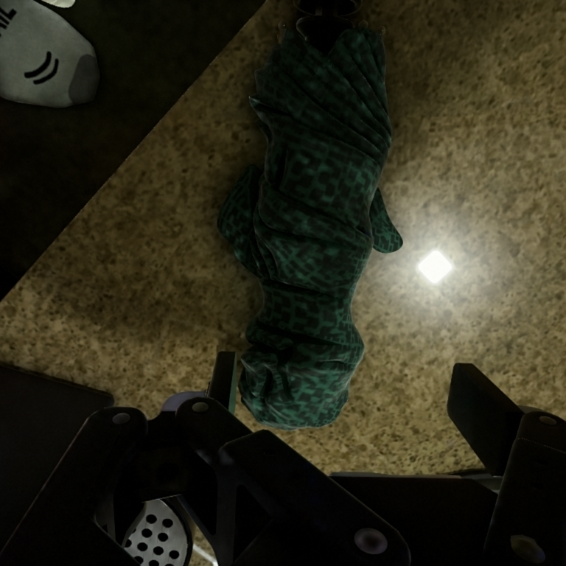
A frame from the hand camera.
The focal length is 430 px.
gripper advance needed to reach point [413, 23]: 100 mm
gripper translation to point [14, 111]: left by 264 mm; up by 129 mm; forward by 283 mm
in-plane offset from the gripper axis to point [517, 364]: right by 137 mm; down by 49 mm
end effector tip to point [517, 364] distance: 179 mm
